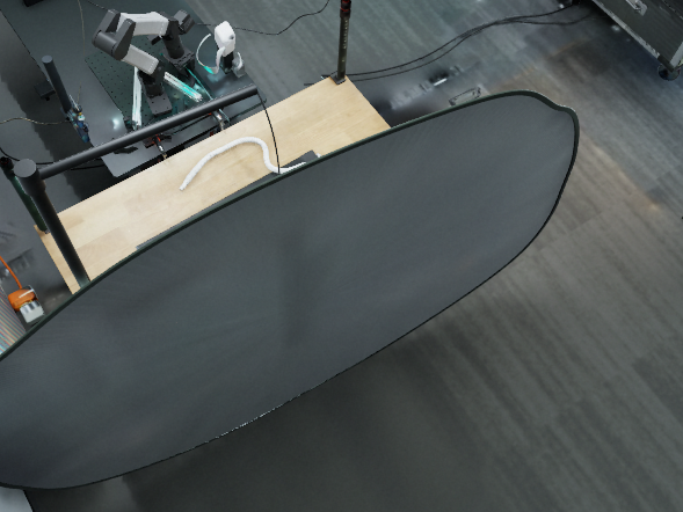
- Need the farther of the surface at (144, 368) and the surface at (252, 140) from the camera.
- The surface at (252, 140) is farther.
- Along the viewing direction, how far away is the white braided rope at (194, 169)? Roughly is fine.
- About 2.6 m from the camera.
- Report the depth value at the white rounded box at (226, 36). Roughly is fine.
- Looks like 2.6 m.
